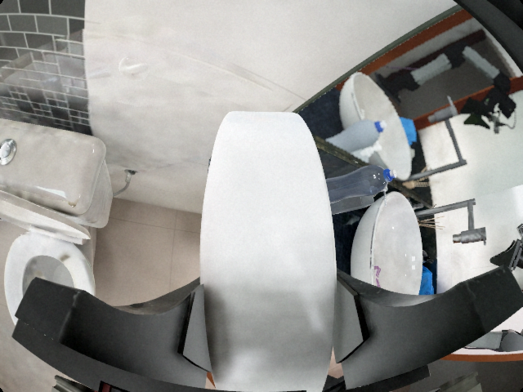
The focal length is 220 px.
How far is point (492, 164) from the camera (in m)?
0.386
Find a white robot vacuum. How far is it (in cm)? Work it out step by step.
Pixel: (292, 281)
Opposite edges: (200, 251), (334, 251)
Span in pixels = 334 - 200 = 134 px
Actual span: about 6.4 cm
Depth = focal length * actual span / span in pixels = 220 * 6.4 / 134 = 10.5 cm
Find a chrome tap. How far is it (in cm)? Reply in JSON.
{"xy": [474, 233], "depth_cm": 38.2}
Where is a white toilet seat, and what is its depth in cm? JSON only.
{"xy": [31, 247], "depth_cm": 43.8}
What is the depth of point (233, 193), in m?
0.114
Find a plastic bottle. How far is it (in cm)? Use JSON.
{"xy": [373, 183], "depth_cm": 41.0}
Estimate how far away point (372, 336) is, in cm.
6.3
